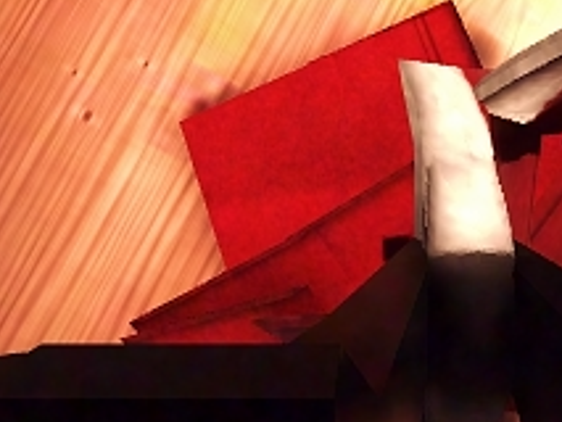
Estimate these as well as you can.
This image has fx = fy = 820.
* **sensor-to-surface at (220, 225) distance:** 14.7 inches
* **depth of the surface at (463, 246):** 4.4 inches
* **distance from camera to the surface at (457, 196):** 4.5 inches
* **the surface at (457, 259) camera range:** 4.4 inches
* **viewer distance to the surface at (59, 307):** 16.3 inches
